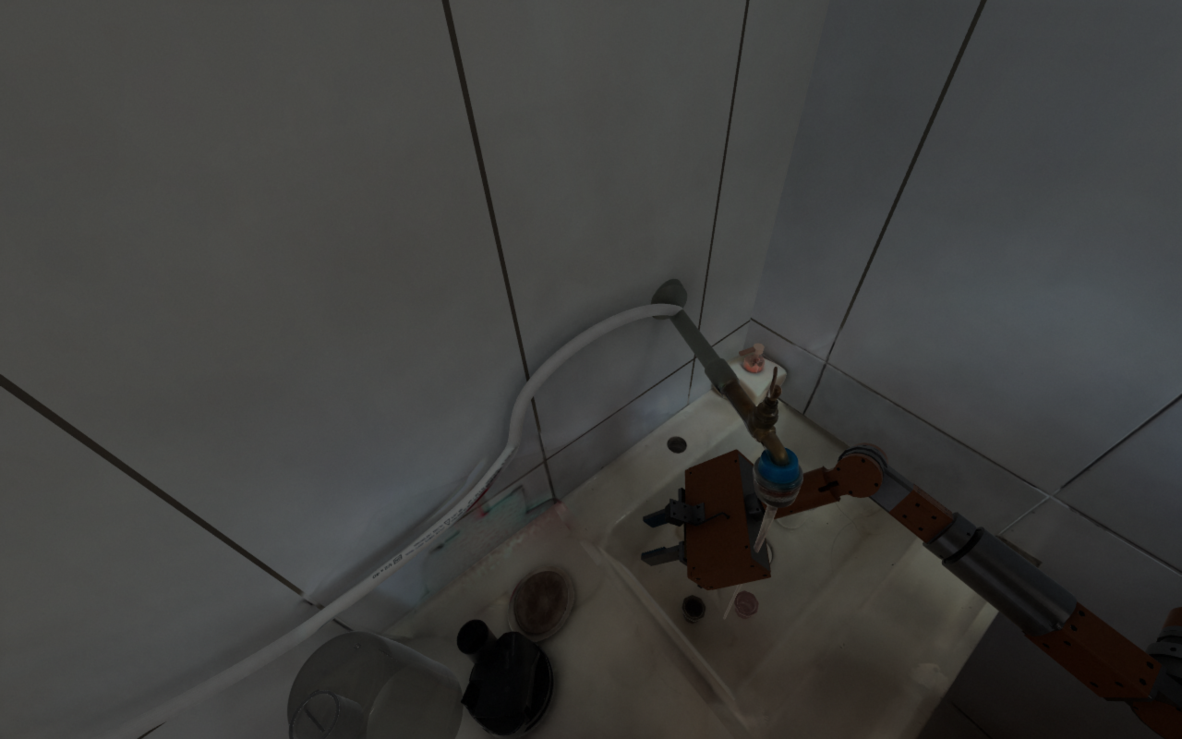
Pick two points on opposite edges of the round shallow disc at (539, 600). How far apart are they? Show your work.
Physical span ≈ 8.7 cm
Opposite edges: (514, 588), (568, 615)
Apparent span = √((568 - 514)² + (615 - 588)²) = 60 px
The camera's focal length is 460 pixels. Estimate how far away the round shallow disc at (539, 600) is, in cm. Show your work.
Distance from the camera = focal length × physical span / apparent span = 460 × 8.7 / 60 = 66.7 cm
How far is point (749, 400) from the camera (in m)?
0.477
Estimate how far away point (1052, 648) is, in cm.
44.1
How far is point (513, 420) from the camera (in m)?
0.509
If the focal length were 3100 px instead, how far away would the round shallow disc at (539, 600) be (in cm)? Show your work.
Distance from the camera = focal length × physical span / apparent span = 3100 × 8.7 / 60 = 449.5 cm
